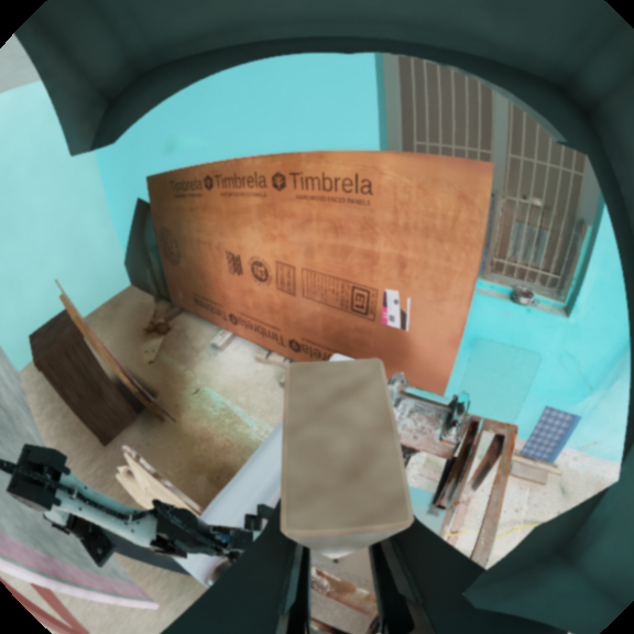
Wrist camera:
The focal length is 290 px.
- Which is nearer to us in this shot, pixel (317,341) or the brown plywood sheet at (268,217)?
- The nearer one is the brown plywood sheet at (268,217).
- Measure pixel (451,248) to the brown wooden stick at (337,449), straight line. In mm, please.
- My estimate is 1158mm.
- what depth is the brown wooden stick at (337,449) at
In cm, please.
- Close to 4.4cm.
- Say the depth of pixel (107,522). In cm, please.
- Approximately 27.0cm.
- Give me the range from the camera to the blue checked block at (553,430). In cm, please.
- Its depth is about 111.8cm.
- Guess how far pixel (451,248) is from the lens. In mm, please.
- That's 1033mm.
